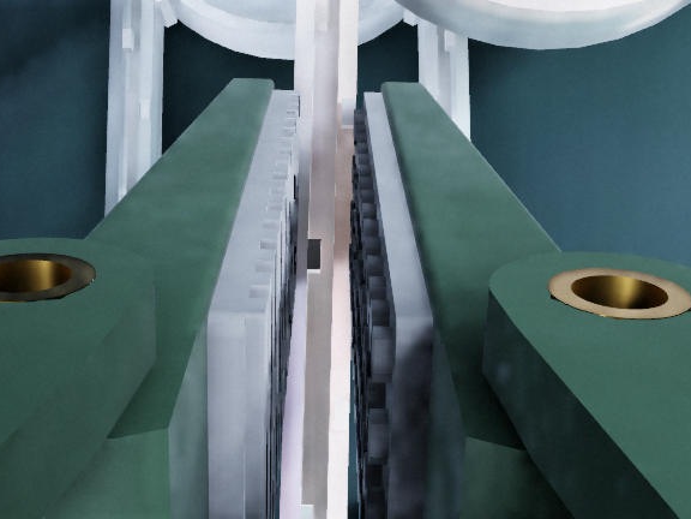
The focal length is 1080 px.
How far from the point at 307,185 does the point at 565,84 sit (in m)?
0.095

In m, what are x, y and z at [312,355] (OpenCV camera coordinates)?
(-0.004, 0.011, 0.129)

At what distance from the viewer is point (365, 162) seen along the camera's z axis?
97 mm

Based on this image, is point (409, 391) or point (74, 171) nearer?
point (409, 391)

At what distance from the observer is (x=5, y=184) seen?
0.654 ft

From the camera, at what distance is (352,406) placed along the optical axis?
0.194 m

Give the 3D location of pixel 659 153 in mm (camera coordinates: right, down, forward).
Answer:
(59, -20, 203)

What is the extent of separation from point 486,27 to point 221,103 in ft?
0.153

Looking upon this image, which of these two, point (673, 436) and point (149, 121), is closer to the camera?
point (673, 436)

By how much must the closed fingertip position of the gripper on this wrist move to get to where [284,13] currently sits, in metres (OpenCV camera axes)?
(-0.009, -0.038, 0.078)

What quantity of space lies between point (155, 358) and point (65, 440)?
0.011 m

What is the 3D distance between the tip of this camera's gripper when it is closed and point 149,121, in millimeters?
76

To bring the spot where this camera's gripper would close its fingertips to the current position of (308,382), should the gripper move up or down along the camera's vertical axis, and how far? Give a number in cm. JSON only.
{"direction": "down", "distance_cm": 2.2}

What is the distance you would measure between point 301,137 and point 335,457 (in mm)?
37

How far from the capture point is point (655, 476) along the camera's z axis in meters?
0.032

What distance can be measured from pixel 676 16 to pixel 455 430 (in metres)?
0.179

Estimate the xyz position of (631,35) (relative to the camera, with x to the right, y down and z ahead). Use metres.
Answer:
(0.054, -0.043, 0.206)

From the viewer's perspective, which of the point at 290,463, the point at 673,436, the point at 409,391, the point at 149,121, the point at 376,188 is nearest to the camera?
the point at 673,436

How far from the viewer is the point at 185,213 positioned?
0.071m

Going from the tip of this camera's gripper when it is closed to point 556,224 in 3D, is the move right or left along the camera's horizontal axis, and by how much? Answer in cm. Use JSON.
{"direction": "right", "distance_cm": 4.1}

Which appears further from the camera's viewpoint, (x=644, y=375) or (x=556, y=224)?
(x=556, y=224)

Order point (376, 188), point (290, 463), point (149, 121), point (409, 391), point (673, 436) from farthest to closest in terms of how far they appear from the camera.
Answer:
point (149, 121) > point (290, 463) > point (376, 188) > point (409, 391) > point (673, 436)

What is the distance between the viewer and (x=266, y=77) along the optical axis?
0.668 feet

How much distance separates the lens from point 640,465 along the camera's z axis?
0.032m

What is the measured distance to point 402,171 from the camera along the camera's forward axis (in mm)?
84

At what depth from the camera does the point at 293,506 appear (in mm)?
118
